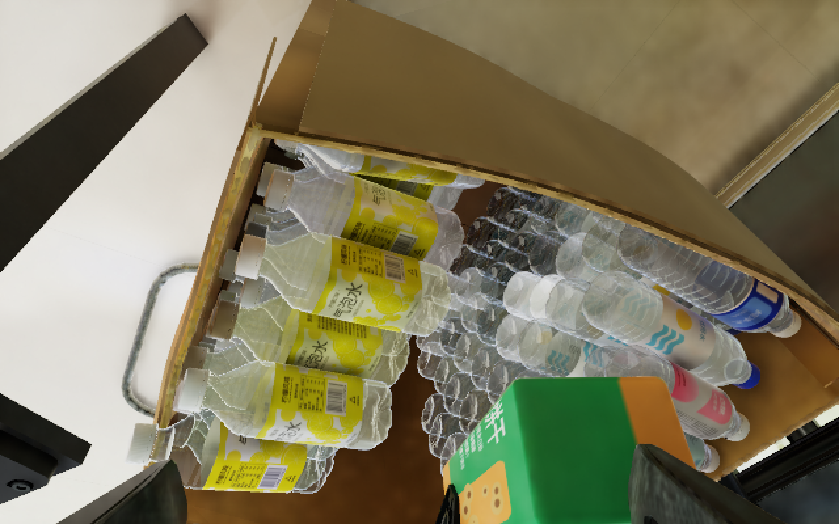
fingertip proximity winner the point at (x=679, y=453) vs the point at (x=387, y=62) = the point at (x=679, y=453)
gap fingertips the lemon soda bottle @ (x=342, y=402) = 32.6 centimetres
the point at (x=222, y=325) offset from gripper (L/R) = left by 14.9 centimetres
the point at (x=222, y=325) camera distance = 39.4 centimetres
